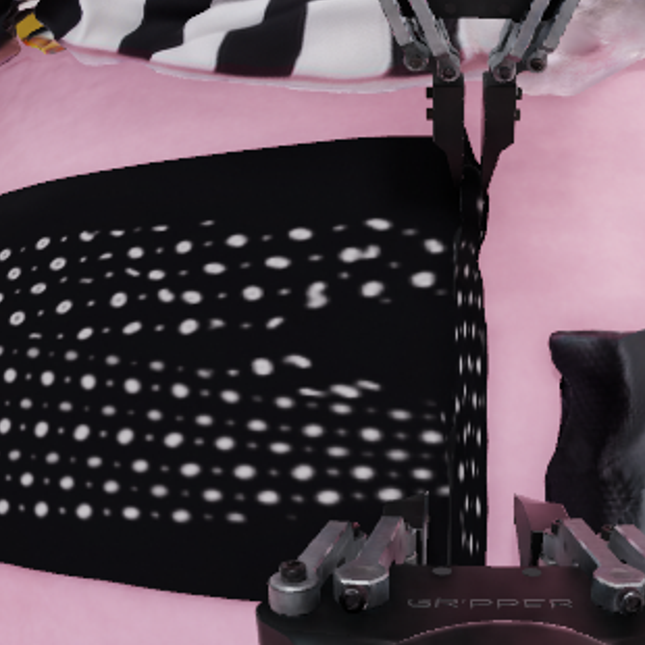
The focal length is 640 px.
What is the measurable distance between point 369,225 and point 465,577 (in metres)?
0.191

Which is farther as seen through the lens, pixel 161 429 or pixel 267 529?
pixel 161 429

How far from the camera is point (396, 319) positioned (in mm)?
268

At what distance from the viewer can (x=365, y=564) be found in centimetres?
12.0

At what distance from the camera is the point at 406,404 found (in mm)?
252

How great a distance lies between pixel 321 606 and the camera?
115 mm

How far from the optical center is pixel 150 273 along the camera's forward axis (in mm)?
301

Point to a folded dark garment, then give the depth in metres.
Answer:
(643, 404), 0.218 metres

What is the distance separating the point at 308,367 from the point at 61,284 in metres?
0.142

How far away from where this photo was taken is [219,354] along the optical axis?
276mm

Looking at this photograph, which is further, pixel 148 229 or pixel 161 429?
pixel 148 229

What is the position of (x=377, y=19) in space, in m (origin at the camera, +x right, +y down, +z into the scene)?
(0.025, -0.169, 0.329)

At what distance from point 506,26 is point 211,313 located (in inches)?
6.94

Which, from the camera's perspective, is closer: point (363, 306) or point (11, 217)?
point (363, 306)

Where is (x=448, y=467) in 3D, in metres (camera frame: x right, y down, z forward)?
(0.049, 0.056, 0.238)

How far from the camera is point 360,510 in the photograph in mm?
237

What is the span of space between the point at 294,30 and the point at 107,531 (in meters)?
0.280

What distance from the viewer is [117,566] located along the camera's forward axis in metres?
0.245
